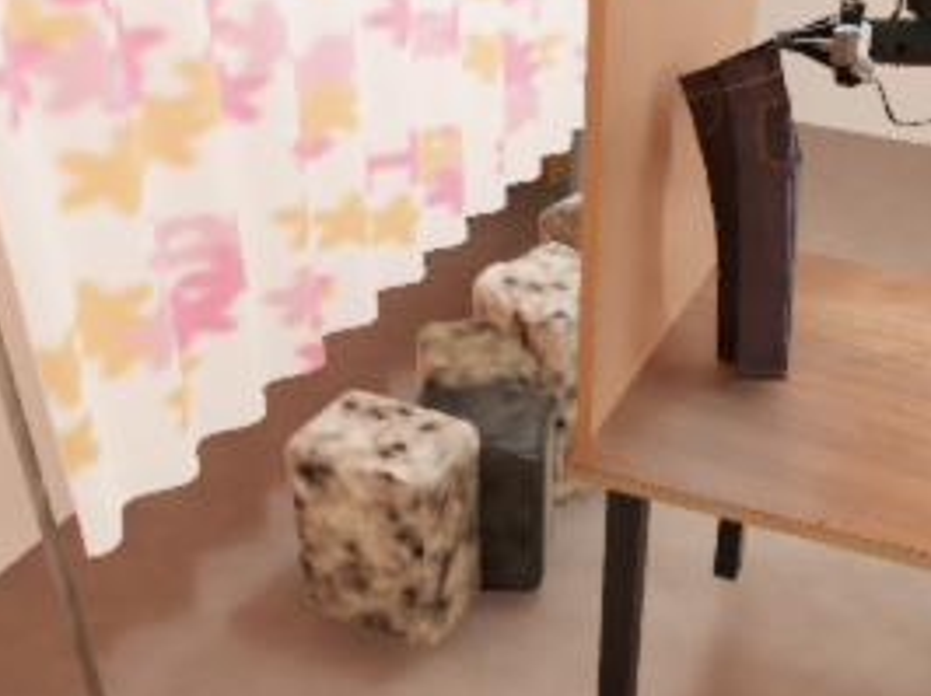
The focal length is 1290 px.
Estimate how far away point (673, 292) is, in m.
2.030
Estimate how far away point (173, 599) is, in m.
2.606
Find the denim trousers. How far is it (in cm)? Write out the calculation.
Position in the image: (754, 246)
Edge pixels: (736, 53), (756, 380)
Size in pixels = sqrt((756 - 736)^2 + (380 - 53)^2) = 328 px
True size: about 46.9 cm
Distance = focal length * true size / size in pixels = 1290 * 46.9 / 328 = 184.5 cm
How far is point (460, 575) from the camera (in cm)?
250.3
